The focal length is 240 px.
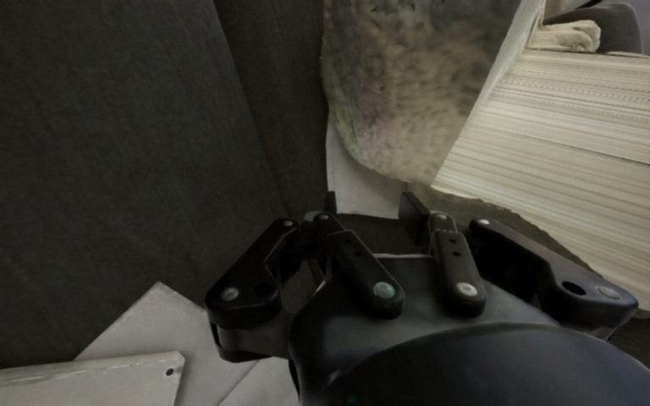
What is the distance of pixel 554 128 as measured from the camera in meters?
0.271

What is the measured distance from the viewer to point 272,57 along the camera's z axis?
23.4 cm

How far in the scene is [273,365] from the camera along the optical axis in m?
0.228

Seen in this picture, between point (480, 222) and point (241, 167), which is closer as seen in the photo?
point (480, 222)

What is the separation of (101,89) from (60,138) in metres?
0.038

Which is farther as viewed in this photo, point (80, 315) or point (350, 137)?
point (350, 137)

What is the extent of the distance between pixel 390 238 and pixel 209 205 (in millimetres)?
262

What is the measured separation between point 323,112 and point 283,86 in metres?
0.053

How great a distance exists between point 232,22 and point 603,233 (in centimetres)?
36.5

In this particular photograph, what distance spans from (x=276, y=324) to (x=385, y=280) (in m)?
0.037

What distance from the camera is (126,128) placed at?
15.9 cm

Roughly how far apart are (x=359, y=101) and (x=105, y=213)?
20.2cm

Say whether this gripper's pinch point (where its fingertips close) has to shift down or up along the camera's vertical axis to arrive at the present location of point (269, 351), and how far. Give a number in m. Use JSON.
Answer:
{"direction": "down", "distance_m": 0.047}

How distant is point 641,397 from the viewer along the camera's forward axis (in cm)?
2.9

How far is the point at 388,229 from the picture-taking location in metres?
0.360

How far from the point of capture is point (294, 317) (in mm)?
73

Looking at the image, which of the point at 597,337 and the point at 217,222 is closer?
the point at 597,337

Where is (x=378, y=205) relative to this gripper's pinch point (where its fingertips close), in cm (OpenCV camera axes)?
(3.7, 0.3, 12.2)

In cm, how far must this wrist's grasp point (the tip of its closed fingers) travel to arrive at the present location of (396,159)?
7.0

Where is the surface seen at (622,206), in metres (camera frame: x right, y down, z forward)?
(0.252, 0.003, 0.202)

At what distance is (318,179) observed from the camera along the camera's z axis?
271 millimetres

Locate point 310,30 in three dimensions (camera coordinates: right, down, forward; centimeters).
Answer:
(-1.6, -18.3, 25.4)

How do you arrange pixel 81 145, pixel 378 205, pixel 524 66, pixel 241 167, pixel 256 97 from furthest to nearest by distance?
1. pixel 524 66
2. pixel 378 205
3. pixel 256 97
4. pixel 241 167
5. pixel 81 145

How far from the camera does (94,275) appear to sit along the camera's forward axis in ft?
0.496

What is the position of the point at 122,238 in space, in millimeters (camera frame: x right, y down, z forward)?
(-135, 23, 159)

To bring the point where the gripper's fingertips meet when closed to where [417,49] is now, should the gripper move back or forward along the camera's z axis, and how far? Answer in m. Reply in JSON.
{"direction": "back", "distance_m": 0.037}

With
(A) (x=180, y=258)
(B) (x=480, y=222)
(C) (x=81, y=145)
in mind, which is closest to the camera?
(B) (x=480, y=222)
